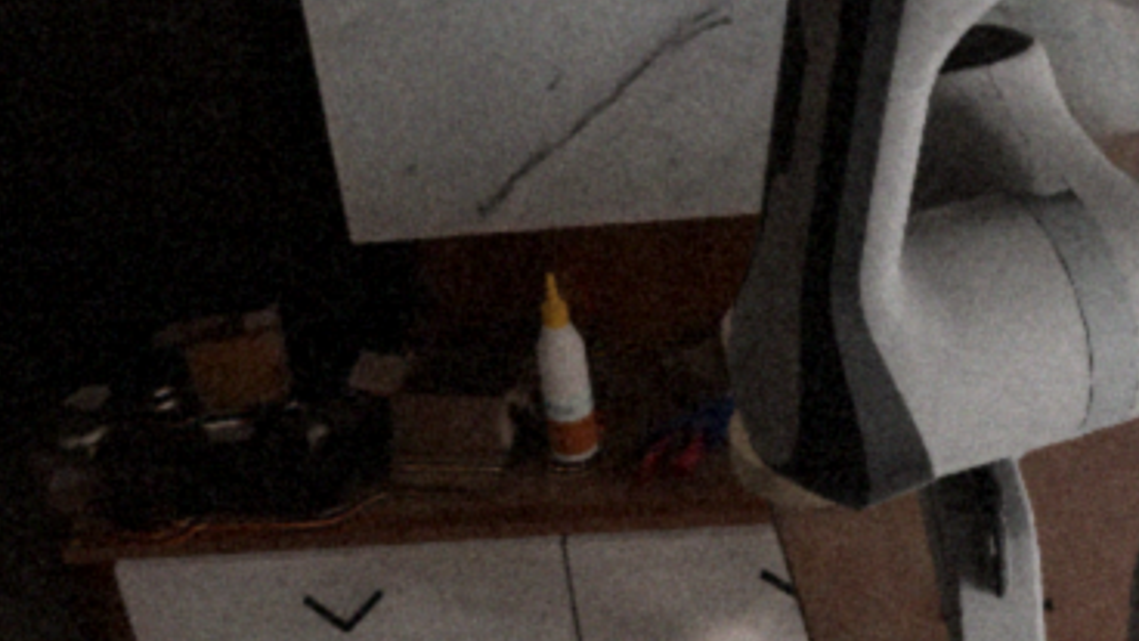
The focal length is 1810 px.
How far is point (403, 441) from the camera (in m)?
2.126
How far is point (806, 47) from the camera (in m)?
0.598
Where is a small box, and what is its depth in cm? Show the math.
Pixel: (249, 357)
Opposite edges: (213, 313), (228, 405)
Apparent span = √((228 − 213)² + (405 − 313)²) = 93 px
True span ≈ 11.6 cm
Distance = focal length × true span / apparent span = 1810 × 11.6 / 93 = 225.8 cm
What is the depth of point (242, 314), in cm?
229.1
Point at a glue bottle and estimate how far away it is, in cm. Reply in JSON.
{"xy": [558, 360], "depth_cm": 202.9}
